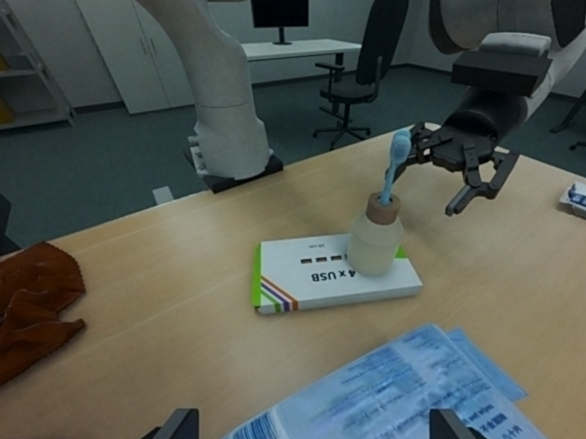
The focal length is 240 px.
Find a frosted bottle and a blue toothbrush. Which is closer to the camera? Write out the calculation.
Frosted bottle: pixel (381, 250), depth: about 29.0 cm
Blue toothbrush: pixel (398, 157), depth: about 21.7 cm
Compare the depths: 21.7 < 29.0
Closer: blue toothbrush
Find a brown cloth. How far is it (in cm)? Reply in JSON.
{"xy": [6, 346], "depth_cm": 25.2}
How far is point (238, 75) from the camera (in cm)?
41.5
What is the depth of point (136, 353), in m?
0.28
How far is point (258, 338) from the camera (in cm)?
29.1
